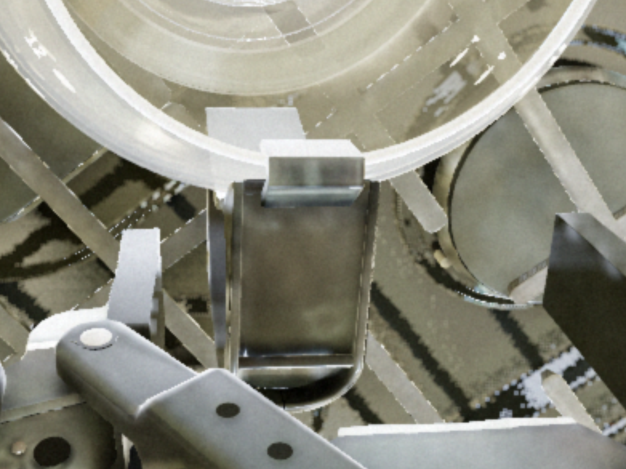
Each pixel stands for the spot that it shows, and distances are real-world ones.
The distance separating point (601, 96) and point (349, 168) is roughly 0.232 meters.
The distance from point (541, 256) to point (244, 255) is 0.240 meters.
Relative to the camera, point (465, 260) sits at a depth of 0.364 meters.
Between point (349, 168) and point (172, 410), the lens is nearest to point (172, 410).
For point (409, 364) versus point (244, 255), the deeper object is point (409, 364).
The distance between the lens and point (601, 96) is 0.341 meters.
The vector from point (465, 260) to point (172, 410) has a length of 0.284 meters.
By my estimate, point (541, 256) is 0.368 meters from the camera.
